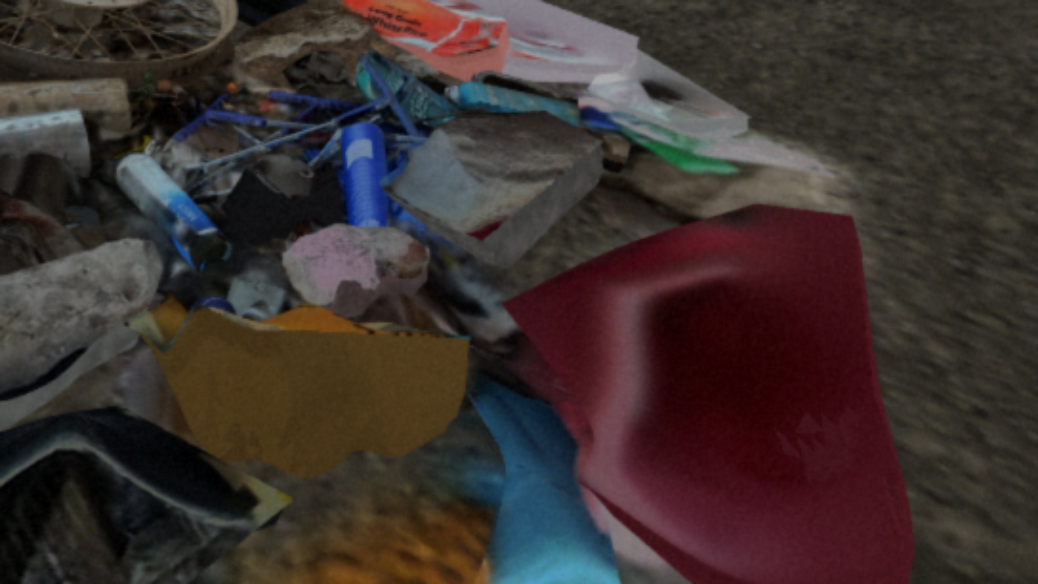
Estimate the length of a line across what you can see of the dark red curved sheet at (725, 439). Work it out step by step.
Real size ≈ 31.5 cm
Endpoints: (582, 467), (885, 410)
Size in the image = √((885 − 582)² + (467 − 410)²) = 308 px
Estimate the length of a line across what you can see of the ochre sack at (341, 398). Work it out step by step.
Real size ≈ 30.8 cm
Endpoints: (156, 359), (450, 421)
Size in the image = √((450 − 156)² + (421 − 359)²) = 300 px
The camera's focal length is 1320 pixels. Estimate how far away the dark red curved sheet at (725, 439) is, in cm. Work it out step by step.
Distance = focal length × real size / size in the image = 1320 × 31.5 / 308 = 135.0 cm
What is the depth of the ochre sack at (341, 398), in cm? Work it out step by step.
Distance = focal length × real size / size in the image = 1320 × 30.8 / 300 = 135.5 cm
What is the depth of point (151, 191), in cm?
166.7
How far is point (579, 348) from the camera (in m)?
1.509
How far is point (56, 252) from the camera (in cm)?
154.7
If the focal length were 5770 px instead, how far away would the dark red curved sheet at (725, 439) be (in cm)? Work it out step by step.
Distance = focal length × real size / size in the image = 5770 × 31.5 / 308 = 590.1 cm
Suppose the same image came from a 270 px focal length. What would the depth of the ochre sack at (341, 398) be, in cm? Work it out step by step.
Distance = focal length × real size / size in the image = 270 × 30.8 / 300 = 27.7 cm
